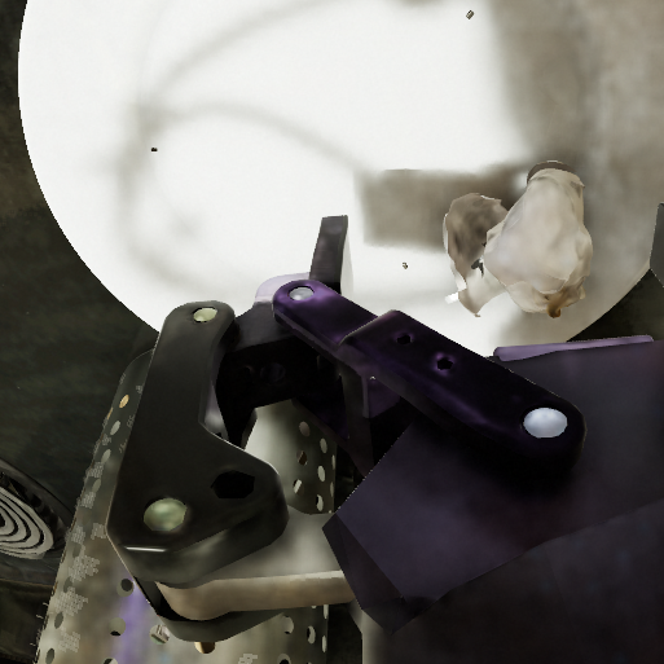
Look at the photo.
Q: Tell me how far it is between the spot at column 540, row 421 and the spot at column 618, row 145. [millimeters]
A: 135 mm
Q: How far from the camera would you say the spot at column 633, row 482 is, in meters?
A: 0.072 m
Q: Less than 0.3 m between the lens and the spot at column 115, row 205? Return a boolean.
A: True
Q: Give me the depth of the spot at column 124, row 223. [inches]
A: 8.0 in
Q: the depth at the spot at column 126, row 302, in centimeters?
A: 22.2 cm
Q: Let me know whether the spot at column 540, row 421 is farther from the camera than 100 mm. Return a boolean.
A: False
